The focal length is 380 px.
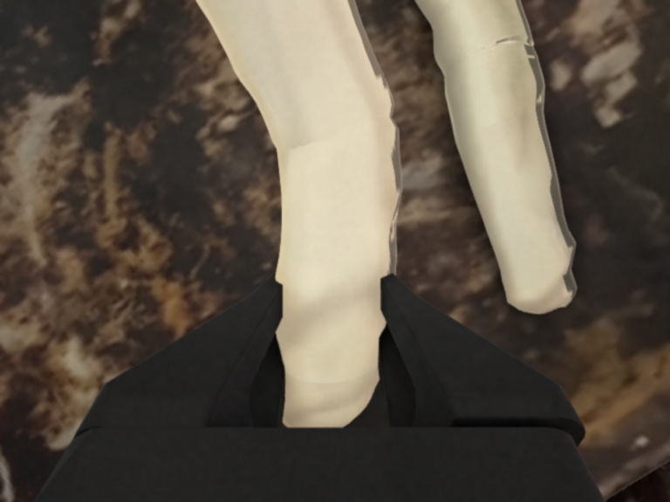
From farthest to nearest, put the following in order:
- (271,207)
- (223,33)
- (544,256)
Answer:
1. (271,207)
2. (544,256)
3. (223,33)

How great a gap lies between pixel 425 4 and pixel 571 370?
0.593 feet

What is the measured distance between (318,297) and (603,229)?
15.0cm

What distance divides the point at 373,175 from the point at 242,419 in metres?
0.067

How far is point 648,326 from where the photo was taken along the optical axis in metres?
0.175

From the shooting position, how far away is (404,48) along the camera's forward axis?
18.1cm

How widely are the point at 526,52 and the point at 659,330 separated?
5.48 inches

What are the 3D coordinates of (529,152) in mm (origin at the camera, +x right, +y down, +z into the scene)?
(79, -40, 154)

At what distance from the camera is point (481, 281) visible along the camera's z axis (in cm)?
18.1

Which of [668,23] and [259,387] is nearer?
[259,387]

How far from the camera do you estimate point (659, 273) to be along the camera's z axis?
0.175 m

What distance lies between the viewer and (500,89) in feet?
0.505

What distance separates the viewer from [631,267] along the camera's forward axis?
17.6cm

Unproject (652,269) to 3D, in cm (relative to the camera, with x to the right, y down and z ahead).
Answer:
(14.6, 0.9, 17.5)

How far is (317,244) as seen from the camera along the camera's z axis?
9.9 centimetres

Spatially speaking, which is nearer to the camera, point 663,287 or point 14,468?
point 663,287

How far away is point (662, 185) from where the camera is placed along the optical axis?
0.570ft

